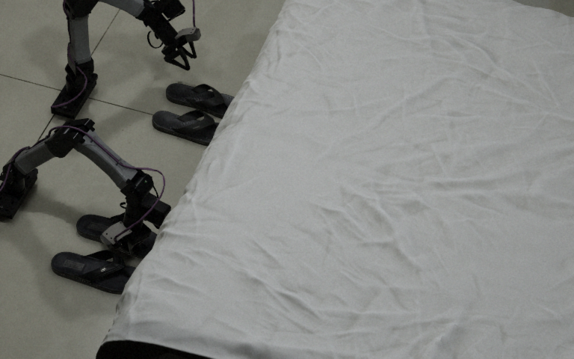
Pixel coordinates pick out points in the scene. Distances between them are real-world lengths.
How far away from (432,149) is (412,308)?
1.847ft

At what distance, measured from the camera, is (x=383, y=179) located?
4055 millimetres

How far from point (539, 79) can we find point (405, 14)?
1.502 feet

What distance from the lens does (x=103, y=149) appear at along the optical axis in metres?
4.217

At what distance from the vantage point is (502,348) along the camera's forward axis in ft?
12.080

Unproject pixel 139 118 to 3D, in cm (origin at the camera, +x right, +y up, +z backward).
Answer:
(-47.5, 19.6, -485.8)

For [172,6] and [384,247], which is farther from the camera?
[172,6]

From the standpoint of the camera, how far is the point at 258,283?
3765mm

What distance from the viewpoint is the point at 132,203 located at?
426.0 cm

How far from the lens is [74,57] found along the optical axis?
4728 millimetres

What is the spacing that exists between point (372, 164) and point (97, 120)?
1.136 meters

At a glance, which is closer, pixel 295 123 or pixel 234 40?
pixel 295 123

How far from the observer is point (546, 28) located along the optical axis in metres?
4.528

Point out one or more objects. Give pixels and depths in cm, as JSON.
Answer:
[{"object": "textured black flip flop", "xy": [188, 130], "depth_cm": 477.5}, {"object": "smooth black flip flop", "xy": [99, 278], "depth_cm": 436.7}]

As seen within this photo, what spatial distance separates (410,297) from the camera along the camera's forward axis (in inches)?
148.52

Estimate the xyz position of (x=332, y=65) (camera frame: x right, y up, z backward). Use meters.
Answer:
(0.130, 0.328, -4.350)

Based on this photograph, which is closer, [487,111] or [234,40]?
[487,111]

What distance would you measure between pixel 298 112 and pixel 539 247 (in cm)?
78.3
